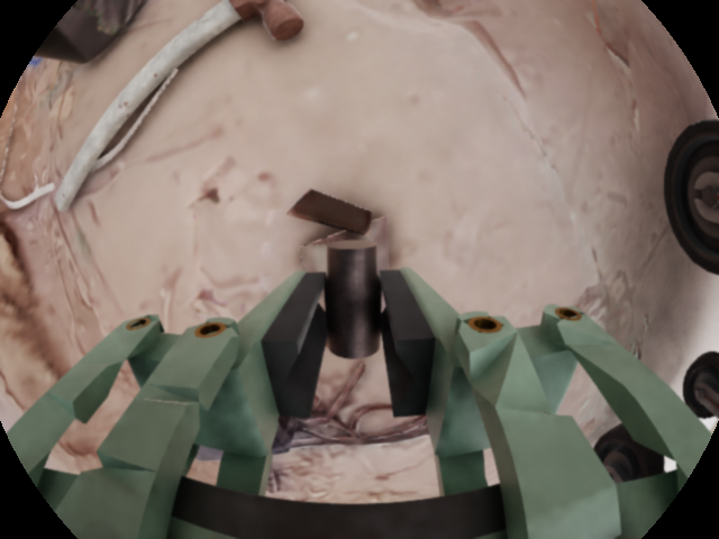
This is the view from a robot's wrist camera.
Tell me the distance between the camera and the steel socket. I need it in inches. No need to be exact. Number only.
3
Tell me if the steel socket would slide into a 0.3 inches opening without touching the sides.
Nope
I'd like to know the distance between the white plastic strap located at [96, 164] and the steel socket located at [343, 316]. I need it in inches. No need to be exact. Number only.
11
